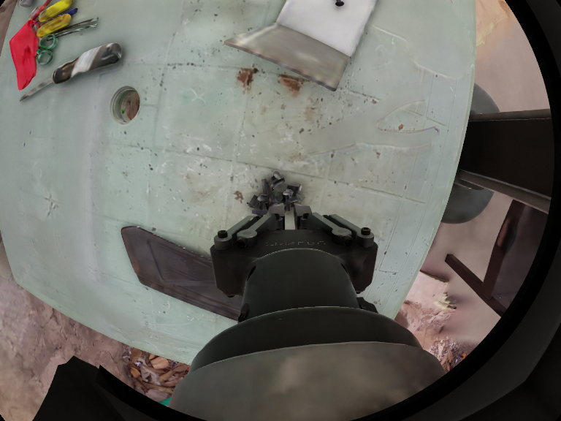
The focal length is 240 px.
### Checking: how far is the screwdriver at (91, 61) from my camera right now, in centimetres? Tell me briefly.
The screwdriver at (91, 61) sits about 17.4 cm away.

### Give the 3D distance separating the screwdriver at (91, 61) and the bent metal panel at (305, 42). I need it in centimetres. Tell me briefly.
Best guess: 24.0 cm.

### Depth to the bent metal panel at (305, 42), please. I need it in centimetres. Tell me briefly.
17.7 cm.

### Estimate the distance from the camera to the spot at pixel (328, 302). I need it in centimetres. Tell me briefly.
About 6.5 cm from the camera.

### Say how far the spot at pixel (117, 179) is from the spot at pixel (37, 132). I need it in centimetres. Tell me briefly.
Close to 19.2 cm.

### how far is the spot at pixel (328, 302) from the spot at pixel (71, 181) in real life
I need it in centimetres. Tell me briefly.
Best guess: 35.4 cm.

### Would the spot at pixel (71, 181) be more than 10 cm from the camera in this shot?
yes

